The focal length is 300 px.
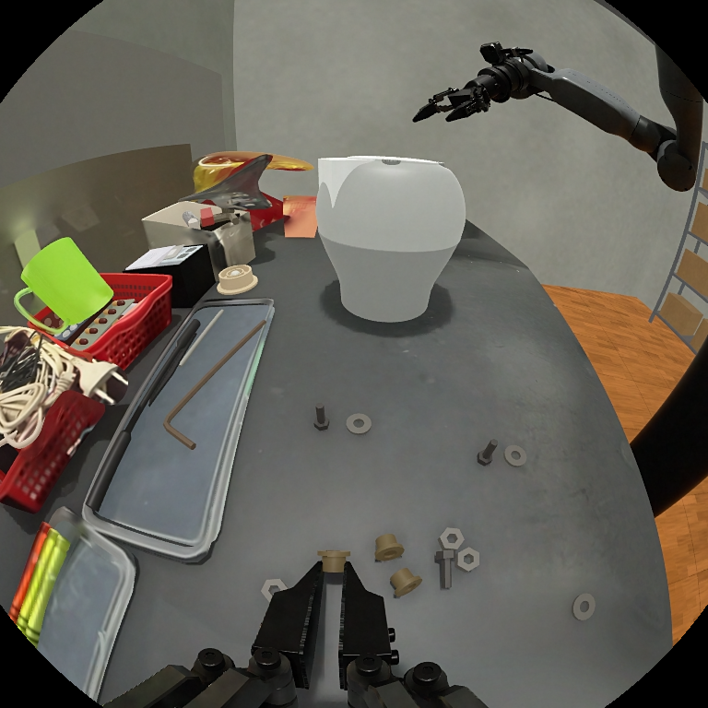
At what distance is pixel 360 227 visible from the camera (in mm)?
204

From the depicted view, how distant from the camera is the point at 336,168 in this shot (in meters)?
0.190

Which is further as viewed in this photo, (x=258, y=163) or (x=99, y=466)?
(x=258, y=163)

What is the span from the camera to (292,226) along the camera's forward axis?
0.472 m

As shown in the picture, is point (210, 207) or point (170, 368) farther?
point (210, 207)

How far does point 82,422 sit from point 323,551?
19.9 centimetres

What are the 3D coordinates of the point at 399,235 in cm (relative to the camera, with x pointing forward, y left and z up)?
(20.2, -3.3, 8.5)

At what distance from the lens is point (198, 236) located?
1.025 ft

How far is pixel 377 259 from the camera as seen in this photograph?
220 millimetres

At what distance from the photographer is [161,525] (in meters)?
0.122

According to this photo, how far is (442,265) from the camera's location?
0.244m

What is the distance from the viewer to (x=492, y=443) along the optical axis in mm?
150

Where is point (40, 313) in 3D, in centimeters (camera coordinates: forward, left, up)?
(20.1, 35.6, 4.5)

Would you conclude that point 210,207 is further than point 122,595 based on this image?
Yes

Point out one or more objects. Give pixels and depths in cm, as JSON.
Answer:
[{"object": "tan flanged bushing", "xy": [333, 563], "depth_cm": 9.8}, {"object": "rounded white container", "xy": [386, 194], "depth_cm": 18.8}]

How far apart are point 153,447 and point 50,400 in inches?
3.17

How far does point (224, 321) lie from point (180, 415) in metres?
0.119

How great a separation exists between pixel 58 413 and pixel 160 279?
179 millimetres
